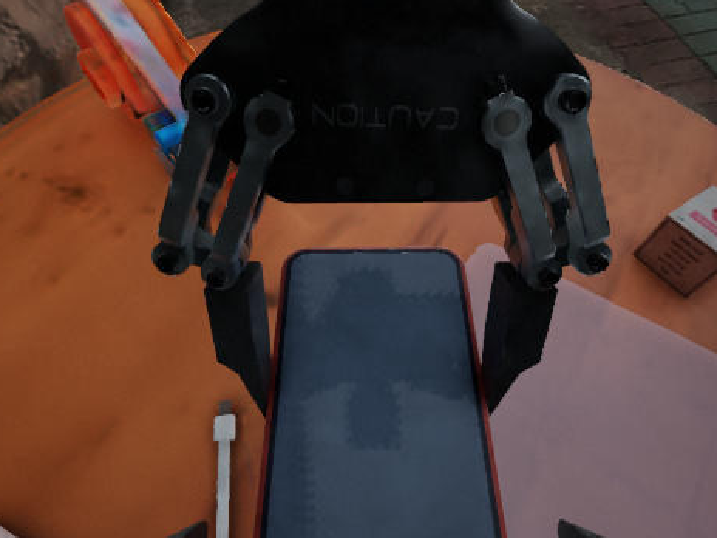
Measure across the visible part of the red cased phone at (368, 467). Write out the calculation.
Physical size ≈ 7.6 cm
Edge pixels: (261, 467), (497, 467)
Size in pixels = 497 - 261 = 236 px
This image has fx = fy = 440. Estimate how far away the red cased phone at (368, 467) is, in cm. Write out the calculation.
Distance from the camera = focal length · physical size / size in pixels = 440 · 7.6 / 236 = 14.2 cm
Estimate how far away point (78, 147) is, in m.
0.348
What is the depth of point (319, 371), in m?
0.158
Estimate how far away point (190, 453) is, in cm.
23.0
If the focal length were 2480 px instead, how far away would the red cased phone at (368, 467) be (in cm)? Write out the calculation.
Distance from the camera = focal length · physical size / size in pixels = 2480 · 7.6 / 236 = 79.9 cm
